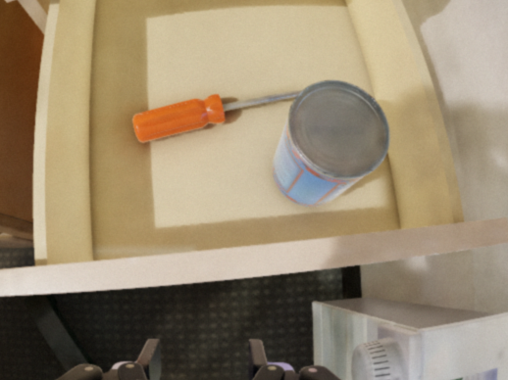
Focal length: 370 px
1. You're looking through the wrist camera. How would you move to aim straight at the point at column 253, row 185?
Go 4.2 cm to the right and 10.5 cm up.
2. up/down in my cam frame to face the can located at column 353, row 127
Looks like up.
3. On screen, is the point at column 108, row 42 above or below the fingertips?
In the image, the point at column 108, row 42 is above the fingertips.
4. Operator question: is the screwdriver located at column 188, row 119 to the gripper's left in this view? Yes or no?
Yes
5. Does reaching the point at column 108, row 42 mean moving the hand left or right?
Confirmed: left.
